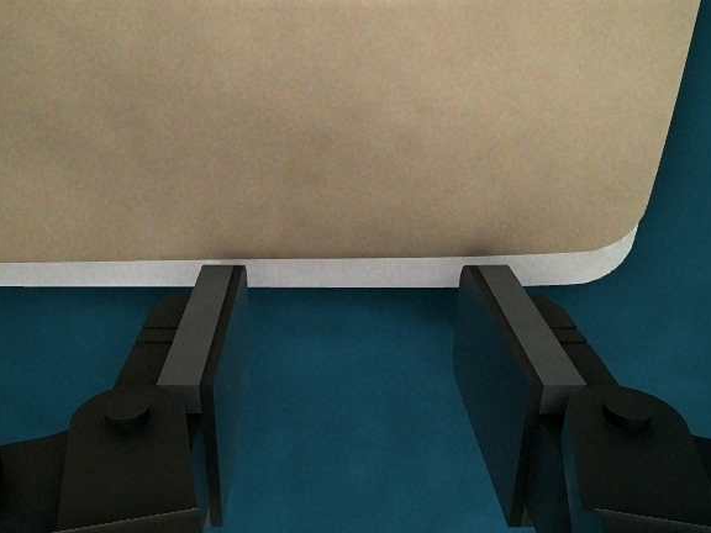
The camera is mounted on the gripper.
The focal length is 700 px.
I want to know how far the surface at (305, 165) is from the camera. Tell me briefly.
10.8 cm from the camera.
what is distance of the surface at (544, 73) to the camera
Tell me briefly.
Its depth is about 10.3 cm.
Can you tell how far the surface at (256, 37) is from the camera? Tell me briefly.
9.8 cm or so.
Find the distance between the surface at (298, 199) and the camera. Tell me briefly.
Around 11.1 cm.
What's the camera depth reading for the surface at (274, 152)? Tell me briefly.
Depth: 10.7 cm.
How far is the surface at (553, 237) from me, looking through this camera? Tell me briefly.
11.7 cm from the camera.
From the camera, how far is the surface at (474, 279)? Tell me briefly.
About 10.9 cm from the camera.
